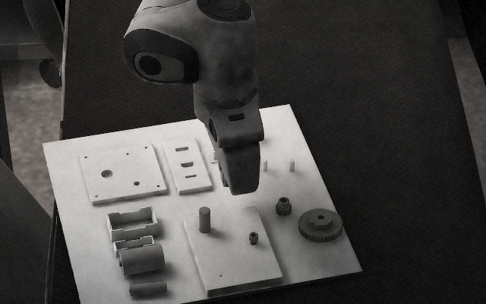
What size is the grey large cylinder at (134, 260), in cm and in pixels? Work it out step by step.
Real size: about 6.2 cm
Edges: (119, 263), (163, 255)
Apparent size = sqrt((163 - 119)^2 + (263 - 255)^2) = 45 px
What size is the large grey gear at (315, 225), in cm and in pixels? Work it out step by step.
Real size: about 6.2 cm
Edges: (298, 225), (343, 225)
Apparent size = 343 - 298 = 45 px
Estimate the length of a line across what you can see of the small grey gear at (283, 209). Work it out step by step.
Real size: about 2.8 cm
Edges: (283, 197), (283, 216)
Apparent size = 216 - 197 = 19 px
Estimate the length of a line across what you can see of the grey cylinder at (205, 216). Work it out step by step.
Real size: about 3.9 cm
Edges: (205, 206), (205, 233)
Apparent size = 233 - 206 = 27 px
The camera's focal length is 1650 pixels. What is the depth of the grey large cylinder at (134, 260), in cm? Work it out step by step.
Distance from the camera = focal length * real size / apparent size = 1650 * 6.2 / 45 = 227.3 cm
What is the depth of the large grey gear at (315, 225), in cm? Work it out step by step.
Distance from the camera = focal length * real size / apparent size = 1650 * 6.2 / 45 = 227.3 cm
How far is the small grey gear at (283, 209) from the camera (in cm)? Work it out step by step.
Distance from the camera = focal length * real size / apparent size = 1650 * 2.8 / 19 = 243.2 cm
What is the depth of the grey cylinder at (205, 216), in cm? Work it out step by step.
Distance from the camera = focal length * real size / apparent size = 1650 * 3.9 / 27 = 238.3 cm
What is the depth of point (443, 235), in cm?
230.7
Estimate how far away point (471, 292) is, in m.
2.218
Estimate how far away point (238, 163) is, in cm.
218.7
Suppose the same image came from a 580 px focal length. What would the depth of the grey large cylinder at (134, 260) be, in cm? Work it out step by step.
Distance from the camera = focal length * real size / apparent size = 580 * 6.2 / 45 = 79.9 cm
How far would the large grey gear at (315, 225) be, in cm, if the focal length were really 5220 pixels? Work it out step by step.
Distance from the camera = focal length * real size / apparent size = 5220 * 6.2 / 45 = 719.2 cm
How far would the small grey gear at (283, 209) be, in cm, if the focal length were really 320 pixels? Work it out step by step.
Distance from the camera = focal length * real size / apparent size = 320 * 2.8 / 19 = 47.2 cm
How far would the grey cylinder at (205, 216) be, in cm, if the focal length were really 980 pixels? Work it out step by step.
Distance from the camera = focal length * real size / apparent size = 980 * 3.9 / 27 = 141.6 cm
